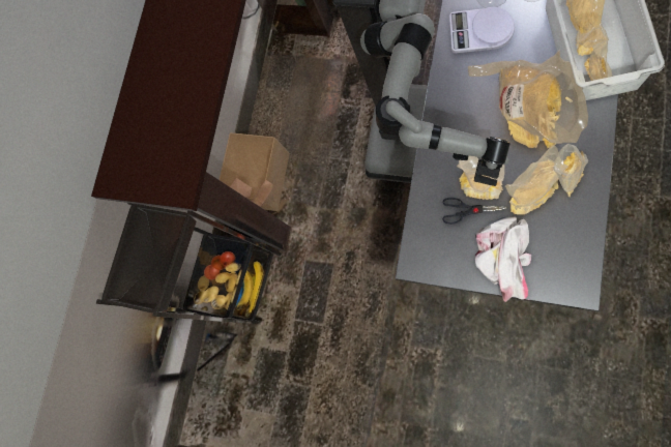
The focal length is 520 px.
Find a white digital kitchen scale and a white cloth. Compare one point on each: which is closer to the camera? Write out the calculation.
White digital kitchen scale: pixel (472, 23), depth ≈ 184.4 cm
White cloth: pixel (493, 257), depth ≈ 166.0 cm
Depths: 166.0 < 184.4
Closer to the camera: white cloth
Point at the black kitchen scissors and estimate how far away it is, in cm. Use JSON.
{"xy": [476, 209], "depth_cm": 172.2}
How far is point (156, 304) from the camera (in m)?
1.827
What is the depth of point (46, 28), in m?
1.522
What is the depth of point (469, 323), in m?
2.491
